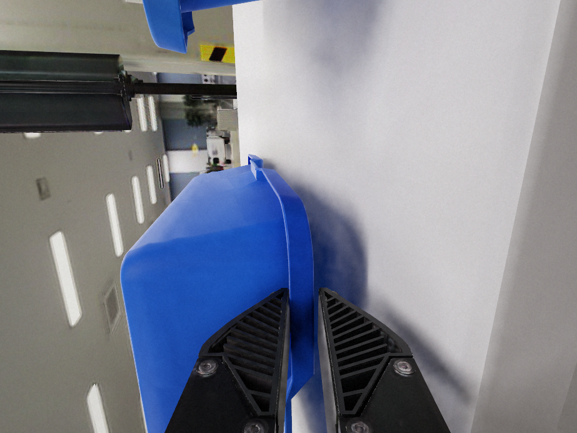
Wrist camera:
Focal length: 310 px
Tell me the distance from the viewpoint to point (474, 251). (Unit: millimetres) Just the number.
80
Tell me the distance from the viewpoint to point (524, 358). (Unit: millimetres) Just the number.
82
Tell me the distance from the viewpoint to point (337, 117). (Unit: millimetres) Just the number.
158
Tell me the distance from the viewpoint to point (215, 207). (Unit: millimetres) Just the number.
188
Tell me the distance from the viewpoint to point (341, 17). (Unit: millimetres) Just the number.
146
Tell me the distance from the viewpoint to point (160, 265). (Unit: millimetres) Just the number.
131
